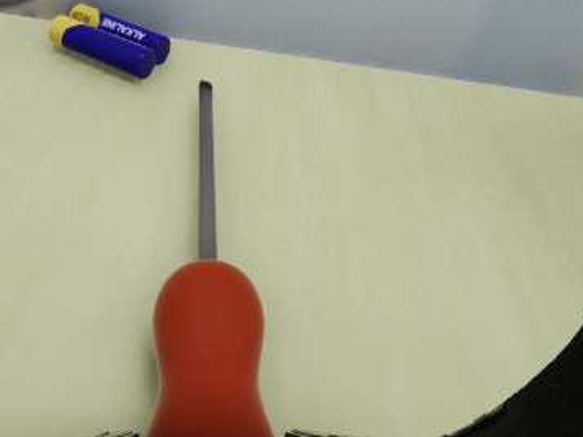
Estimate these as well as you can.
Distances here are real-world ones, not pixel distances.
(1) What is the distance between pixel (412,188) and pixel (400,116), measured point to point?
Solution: around 4.9 centimetres
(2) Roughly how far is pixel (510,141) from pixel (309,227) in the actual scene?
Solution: around 11.3 centimetres
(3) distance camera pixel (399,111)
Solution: around 24.2 centimetres
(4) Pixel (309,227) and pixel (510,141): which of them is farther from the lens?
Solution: pixel (510,141)
